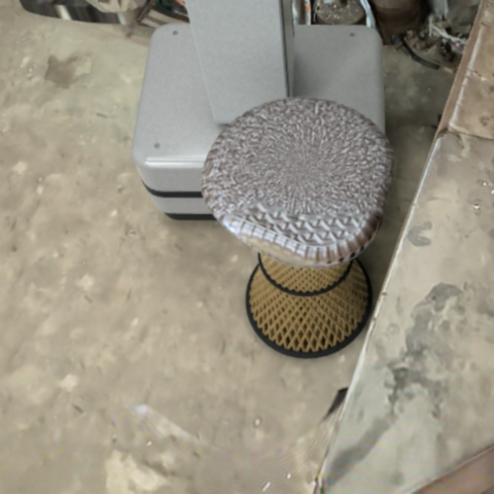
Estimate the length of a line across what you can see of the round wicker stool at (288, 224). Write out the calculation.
True size ≈ 24.7 cm
Edges: (211, 212), (374, 238)
Apparent size = √((374 − 211)² + (238 − 212)²) = 165 px
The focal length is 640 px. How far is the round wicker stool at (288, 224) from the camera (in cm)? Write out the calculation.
Depth = focal length × true size ÷ apparent size = 640 × 24.7 ÷ 165 = 95.8 cm
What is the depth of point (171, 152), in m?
1.298
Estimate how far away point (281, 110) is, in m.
1.031
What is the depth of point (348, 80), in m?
1.379
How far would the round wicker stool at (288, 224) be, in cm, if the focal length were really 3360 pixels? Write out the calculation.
Depth = focal length × true size ÷ apparent size = 3360 × 24.7 ÷ 165 = 503.0 cm
